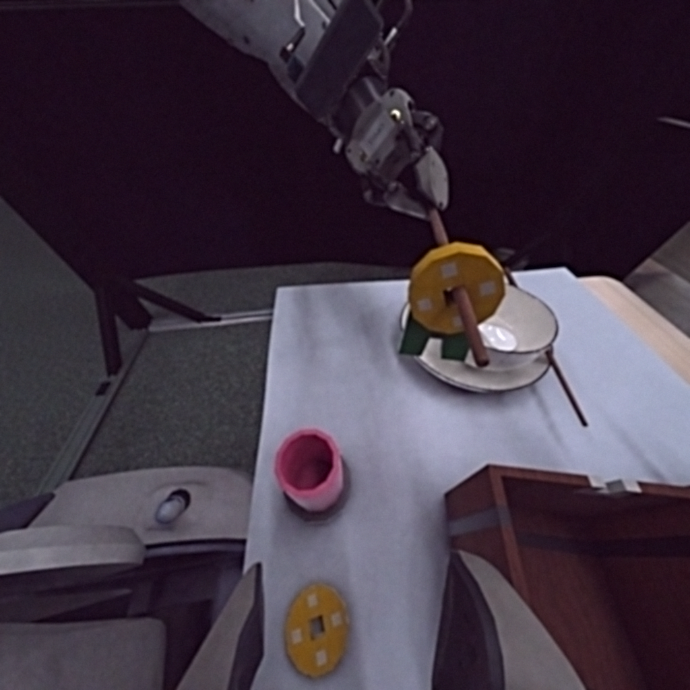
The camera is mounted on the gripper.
I'd like the distance from the camera to the yellow disc at pixel (328,643).
approximately 17.3 centimetres
Does the gap between the lens and the pink cylindrical container at pixel (310,454) exceed 48 centimetres? (yes/no)
no
The pink cylindrical container at pixel (310,454) and the yellow disc at pixel (328,643): distance?
approximately 12.0 centimetres
Is the brown chopstick at pixel (471,331) farther from the camera than the point at (63,241)? (yes/no)
no
How far back from the lens is the point at (678,110)?
approximately 85.3 centimetres
camera to the point at (288,517) distance pls
approximately 23.0 centimetres
Which sits closer to the camera, the point at (451,538) or the point at (558,185), in this frame?
the point at (451,538)
is the point at (513,290) further away than 50 centimetres from cam
(yes/no)
no
